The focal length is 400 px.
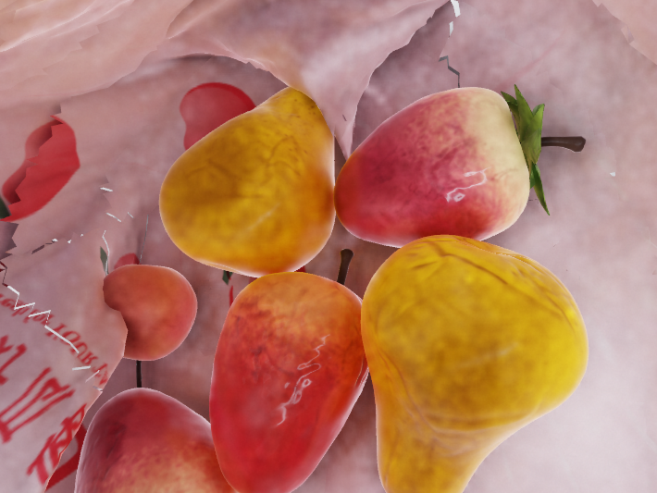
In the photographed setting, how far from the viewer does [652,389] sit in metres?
0.113

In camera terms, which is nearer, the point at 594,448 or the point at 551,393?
the point at 551,393

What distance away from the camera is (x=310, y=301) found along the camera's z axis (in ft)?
0.411

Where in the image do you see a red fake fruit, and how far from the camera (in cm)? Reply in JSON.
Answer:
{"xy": [311, 322], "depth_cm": 12.3}

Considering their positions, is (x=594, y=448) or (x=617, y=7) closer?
(x=617, y=7)

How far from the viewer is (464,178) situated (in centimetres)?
11.8

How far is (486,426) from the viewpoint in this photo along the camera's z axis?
0.295 feet

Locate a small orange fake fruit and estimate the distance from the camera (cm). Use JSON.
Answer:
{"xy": [156, 289], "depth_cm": 16.6}

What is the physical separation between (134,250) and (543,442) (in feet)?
0.639

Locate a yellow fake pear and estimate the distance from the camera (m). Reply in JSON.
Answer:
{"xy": [254, 181], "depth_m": 0.139}

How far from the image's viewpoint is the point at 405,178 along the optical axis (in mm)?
127

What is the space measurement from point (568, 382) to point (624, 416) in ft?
0.176

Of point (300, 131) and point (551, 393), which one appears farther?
point (300, 131)

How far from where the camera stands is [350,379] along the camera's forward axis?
12.5 cm

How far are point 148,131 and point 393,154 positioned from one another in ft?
0.444

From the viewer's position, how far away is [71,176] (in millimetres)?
191

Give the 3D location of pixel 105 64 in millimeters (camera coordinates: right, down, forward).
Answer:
(-78, -65, 160)

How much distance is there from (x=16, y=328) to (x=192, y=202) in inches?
2.72

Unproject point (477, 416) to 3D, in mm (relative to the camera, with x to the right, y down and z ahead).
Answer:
(35, 40, 88)

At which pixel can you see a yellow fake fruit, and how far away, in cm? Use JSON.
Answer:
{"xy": [436, 367], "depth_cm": 8.9}

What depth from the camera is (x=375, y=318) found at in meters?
0.103
